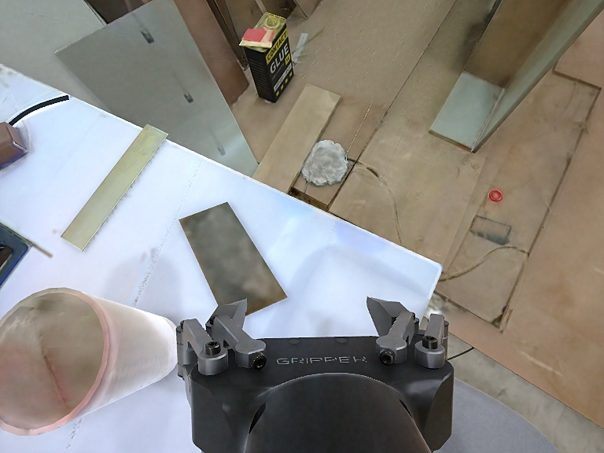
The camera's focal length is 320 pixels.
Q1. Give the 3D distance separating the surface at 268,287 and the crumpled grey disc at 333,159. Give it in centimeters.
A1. 89.9 centimeters

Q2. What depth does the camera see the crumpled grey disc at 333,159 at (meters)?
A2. 1.128 meters

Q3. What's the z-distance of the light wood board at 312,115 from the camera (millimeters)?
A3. 1218 millimeters

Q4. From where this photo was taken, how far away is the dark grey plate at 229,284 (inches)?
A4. 11.6 inches

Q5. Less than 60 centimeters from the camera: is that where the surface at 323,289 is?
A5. yes

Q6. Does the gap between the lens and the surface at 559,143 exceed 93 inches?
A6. no

